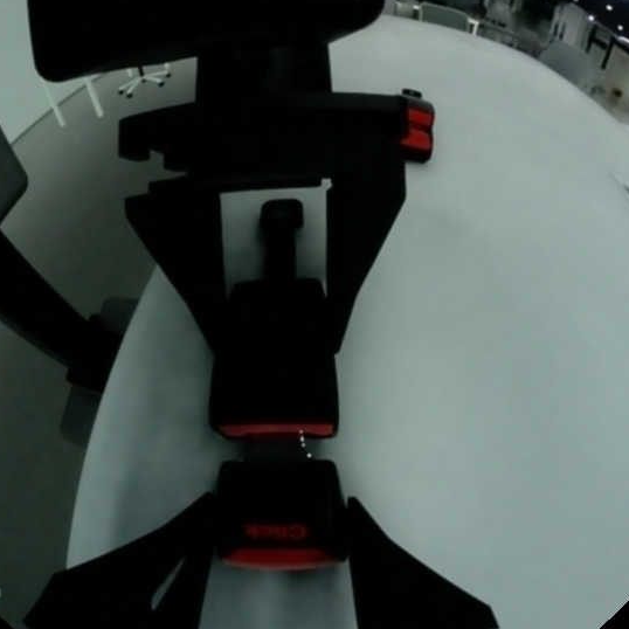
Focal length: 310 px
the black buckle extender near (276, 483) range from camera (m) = 0.100
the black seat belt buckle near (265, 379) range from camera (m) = 0.112
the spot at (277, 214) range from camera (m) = 0.210
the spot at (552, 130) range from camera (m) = 0.354
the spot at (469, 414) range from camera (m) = 0.143
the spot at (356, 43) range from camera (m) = 0.535
